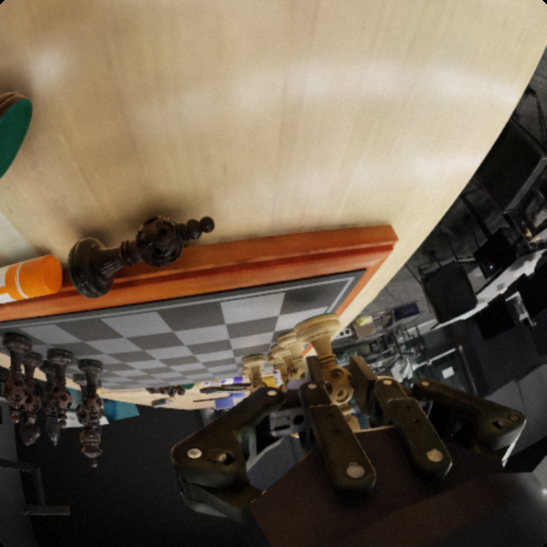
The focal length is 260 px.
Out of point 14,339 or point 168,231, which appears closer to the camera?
point 168,231

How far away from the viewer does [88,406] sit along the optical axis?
0.609ft

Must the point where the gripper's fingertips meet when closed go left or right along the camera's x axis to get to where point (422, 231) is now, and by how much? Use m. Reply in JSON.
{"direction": "right", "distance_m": 0.073}

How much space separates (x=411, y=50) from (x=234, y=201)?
0.097m

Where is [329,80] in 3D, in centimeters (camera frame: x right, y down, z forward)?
(1.9, -6.5, 7.1)

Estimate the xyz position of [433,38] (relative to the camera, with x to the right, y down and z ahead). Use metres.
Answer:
(0.057, -0.083, 0.055)

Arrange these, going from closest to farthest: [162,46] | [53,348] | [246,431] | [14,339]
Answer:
[162,46] → [246,431] → [14,339] → [53,348]

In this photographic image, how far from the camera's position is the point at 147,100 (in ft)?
0.211

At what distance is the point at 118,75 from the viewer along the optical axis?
0.053 metres

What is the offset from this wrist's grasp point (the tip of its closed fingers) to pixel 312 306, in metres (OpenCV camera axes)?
(-0.008, -0.036, 0.036)

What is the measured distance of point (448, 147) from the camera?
104 mm

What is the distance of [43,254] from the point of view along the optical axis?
0.106 metres

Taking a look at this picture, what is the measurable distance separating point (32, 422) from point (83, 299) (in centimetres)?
16.6

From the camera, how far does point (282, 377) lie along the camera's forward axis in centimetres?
29.9

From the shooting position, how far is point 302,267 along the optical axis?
143 mm

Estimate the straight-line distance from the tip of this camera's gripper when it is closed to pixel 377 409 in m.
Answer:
0.050

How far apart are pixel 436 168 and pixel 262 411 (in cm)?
14.6

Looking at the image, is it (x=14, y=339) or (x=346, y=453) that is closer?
(x=346, y=453)

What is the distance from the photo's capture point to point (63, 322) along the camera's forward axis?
13.2 cm

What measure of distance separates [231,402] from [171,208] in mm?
1139

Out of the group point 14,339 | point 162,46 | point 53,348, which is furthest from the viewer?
point 53,348

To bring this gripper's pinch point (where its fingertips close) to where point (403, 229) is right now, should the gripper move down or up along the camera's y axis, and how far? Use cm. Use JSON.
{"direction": "up", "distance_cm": 9.1}

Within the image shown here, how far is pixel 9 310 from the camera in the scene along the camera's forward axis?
108 mm

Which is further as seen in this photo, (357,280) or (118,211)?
(357,280)

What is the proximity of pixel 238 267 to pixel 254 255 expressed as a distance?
0.033 feet

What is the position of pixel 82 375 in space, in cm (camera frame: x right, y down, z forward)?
(-24.1, 12.9, 25.6)

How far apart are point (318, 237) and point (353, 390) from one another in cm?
9.1
